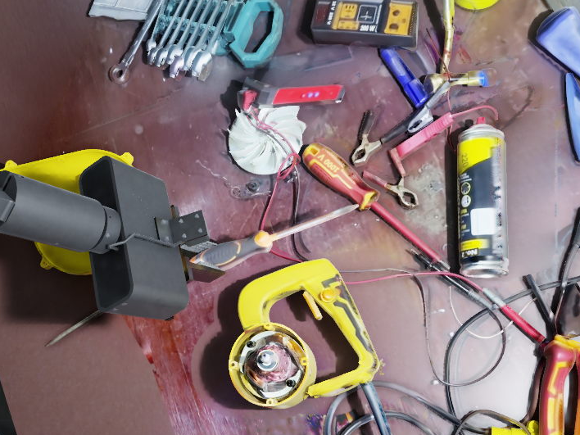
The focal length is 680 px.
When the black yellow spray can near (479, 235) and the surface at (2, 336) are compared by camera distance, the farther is the surface at (2, 336).
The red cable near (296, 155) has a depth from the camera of 818 mm.
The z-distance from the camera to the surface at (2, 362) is 846 mm.
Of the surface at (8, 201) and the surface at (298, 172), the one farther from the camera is the surface at (298, 172).
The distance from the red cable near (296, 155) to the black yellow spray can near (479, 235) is 235 mm.
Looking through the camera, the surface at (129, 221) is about 615 mm away.
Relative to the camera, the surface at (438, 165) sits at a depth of 813 mm.
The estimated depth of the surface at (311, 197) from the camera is 832 mm.
